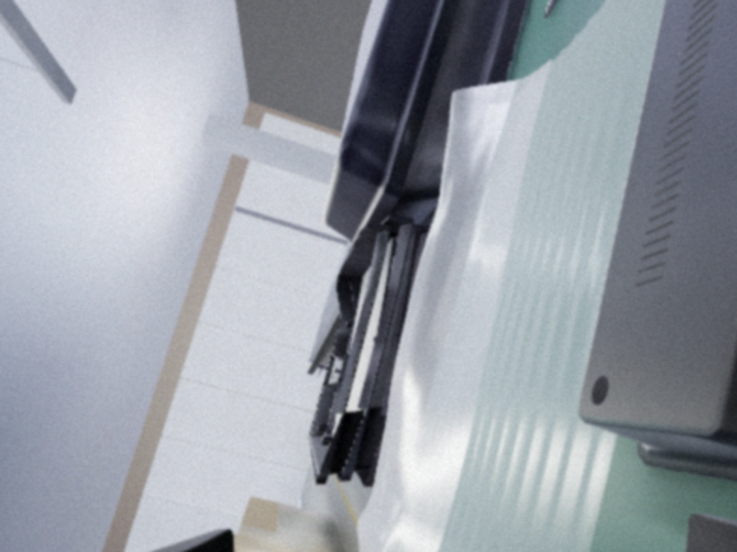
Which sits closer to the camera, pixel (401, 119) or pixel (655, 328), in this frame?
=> pixel (655, 328)
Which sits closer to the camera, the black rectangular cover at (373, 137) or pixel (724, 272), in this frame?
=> pixel (724, 272)
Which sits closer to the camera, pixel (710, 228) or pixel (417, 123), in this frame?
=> pixel (710, 228)
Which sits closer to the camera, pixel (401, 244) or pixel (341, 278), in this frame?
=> pixel (401, 244)
